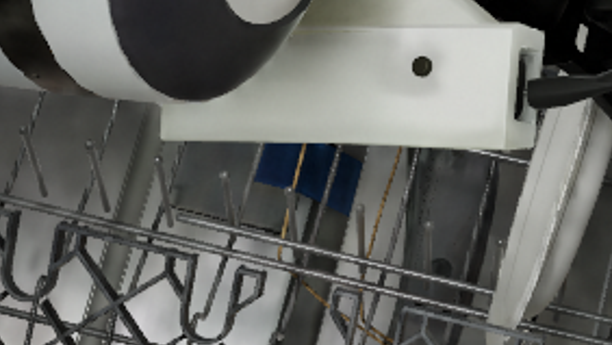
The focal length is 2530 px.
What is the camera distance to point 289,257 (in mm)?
1539

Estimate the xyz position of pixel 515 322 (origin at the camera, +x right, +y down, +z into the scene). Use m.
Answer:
(0.082, 0.059, 0.989)

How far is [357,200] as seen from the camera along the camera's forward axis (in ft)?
5.145

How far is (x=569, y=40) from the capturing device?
0.907 metres

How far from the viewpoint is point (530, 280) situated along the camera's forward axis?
3.198 ft

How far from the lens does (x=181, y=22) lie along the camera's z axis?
69.1 centimetres

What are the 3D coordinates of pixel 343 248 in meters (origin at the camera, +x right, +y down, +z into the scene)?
(0.023, 0.047, 1.558)

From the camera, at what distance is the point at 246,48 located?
2.327 ft

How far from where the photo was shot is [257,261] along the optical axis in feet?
3.768

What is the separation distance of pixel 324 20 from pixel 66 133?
2.613 ft

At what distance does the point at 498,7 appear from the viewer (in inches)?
34.73

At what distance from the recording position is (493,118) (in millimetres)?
769

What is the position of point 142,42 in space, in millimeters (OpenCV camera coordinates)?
(-45, -35, 692)
